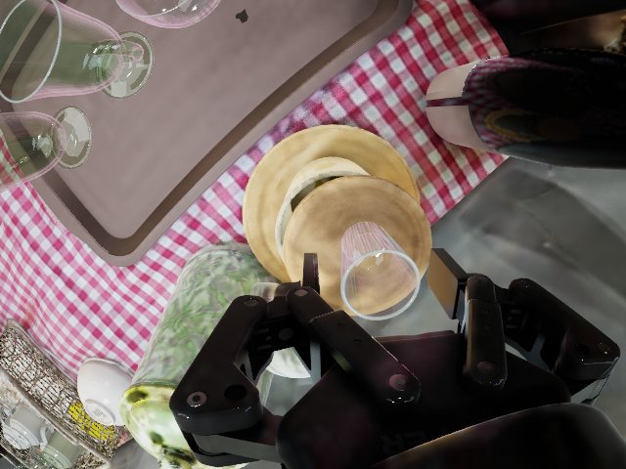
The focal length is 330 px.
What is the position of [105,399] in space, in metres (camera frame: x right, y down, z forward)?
(-0.262, 0.208, 0.316)

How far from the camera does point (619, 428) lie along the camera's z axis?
0.242 ft

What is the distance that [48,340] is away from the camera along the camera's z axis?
1.118ft

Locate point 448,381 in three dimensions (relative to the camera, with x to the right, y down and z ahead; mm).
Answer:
(37, 40, 76)

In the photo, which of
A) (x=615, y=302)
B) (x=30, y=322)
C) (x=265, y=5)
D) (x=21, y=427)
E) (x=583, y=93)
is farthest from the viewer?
(x=21, y=427)

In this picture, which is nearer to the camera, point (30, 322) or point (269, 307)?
point (269, 307)

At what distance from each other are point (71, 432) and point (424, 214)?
0.508 metres

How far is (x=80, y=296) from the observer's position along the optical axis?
33.4 centimetres

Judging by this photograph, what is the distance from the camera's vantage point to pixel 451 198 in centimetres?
30.4

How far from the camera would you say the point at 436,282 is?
0.155m

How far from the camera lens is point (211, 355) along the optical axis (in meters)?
0.087

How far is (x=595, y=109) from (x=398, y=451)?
5.51 inches

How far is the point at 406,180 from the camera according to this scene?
0.879ft

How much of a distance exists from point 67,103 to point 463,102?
14.83 inches

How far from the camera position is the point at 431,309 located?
0.775ft

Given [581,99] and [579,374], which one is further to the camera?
[581,99]

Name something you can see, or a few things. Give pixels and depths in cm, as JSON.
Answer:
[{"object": "rectangular woven basket", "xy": [17, 356], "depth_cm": 30.6}, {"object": "dark bottle", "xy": [473, 106], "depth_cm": 18.2}, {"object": "small clear glass", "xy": [380, 274], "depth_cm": 18.8}]

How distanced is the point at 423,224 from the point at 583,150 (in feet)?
0.359
